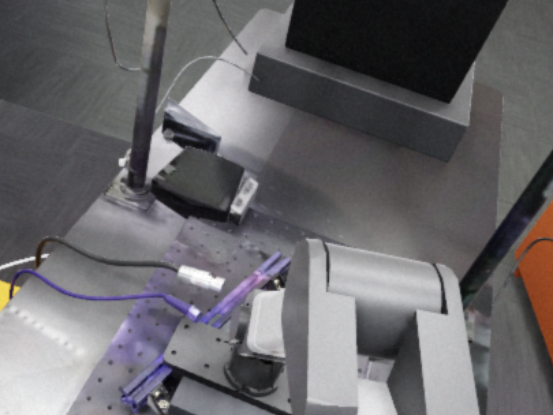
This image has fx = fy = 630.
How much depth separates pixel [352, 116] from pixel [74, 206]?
80 cm
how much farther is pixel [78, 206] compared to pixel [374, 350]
166 cm
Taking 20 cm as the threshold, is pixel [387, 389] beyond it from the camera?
yep
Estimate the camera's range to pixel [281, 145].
114 cm
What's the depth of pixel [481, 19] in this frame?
105 cm
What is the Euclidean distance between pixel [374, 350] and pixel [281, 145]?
80 cm
